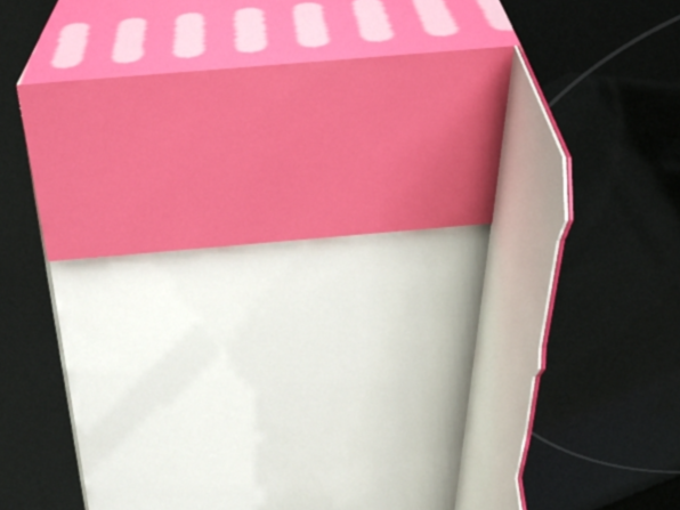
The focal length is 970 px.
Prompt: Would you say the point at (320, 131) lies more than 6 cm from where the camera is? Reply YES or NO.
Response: YES.

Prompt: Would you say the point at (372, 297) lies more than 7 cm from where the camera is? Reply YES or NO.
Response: YES.

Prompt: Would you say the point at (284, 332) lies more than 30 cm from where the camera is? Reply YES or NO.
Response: NO.

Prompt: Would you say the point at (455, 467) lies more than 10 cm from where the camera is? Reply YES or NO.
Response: YES.

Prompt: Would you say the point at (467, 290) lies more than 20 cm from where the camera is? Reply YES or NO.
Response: NO.

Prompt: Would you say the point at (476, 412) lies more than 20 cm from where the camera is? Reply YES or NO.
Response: NO.

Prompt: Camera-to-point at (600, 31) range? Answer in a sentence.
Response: The point at (600, 31) sits about 28.0 cm away.

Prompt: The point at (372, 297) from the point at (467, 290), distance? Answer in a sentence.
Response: I'd say 1.3 cm.

